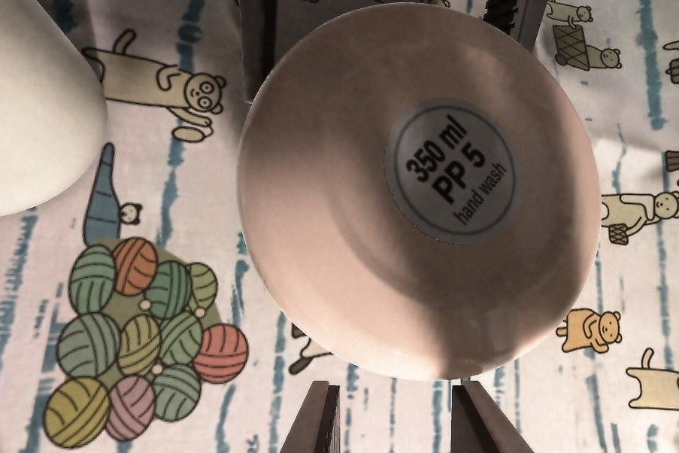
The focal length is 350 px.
**Looking at the gripper, is the surface at 77,142 off to its left or its right? Format: JSON**
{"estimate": "left"}

**Tell me whether the jaws would still fall short of the surface at 30,139 once pushed 7 mm along their axis. Format: JSON**
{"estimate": true}

**How far past the fingertips, in the pointing direction, is the surface at 77,142 in millimetres? Format: JSON**
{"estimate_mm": 36}

**How far left or right of the fingertips is the surface at 30,139 in millimetres? Format: JSON Count right as positive.**
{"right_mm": -108}

**Which ways, and how much each, should the gripper shift so its fingertips land on the surface at 7,114 in millimetres? Format: JSON Use signs: + is right and up and forward.**
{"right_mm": -104, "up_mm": 82, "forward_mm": 8}

**vertical gripper-frame offset to the surface at 77,142 in millimetres? Format: JSON Use signs: + is up.**
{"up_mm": 79}

